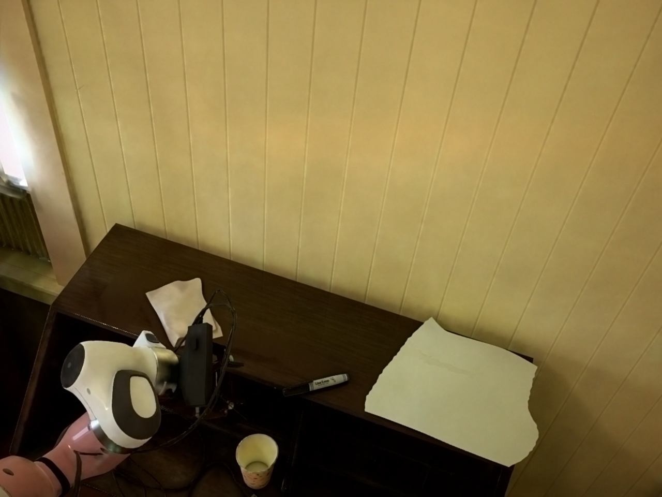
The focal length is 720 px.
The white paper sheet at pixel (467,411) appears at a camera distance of 1.46 m.
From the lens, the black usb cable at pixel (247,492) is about 1.56 m away.
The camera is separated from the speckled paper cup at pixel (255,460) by 1.60 m.
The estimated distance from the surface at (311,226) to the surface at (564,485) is 1.01 m.
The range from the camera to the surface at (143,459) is 1.59 m.
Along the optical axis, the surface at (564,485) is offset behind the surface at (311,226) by 0.38 m.
